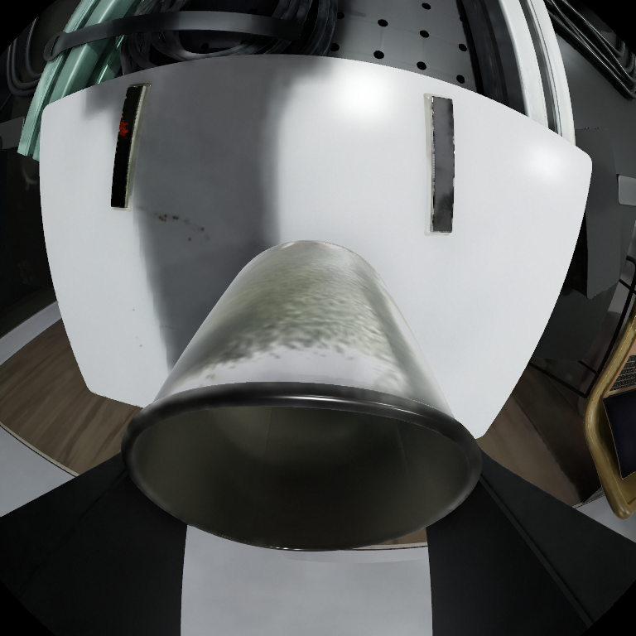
Prompt: Looking down from my wrist, is the dark grey strap at x=201, y=21 off to my left?
Response: Yes.

Prompt: I want to know how far the dark grey strap at x=201, y=21 is from the camera.
Response: Approx. 7 centimetres.

Prompt: How far above or below the gripper's pointing line is the dark grey strap at x=201, y=21 in the wrist camera image?
Response: Up: 17 centimetres.

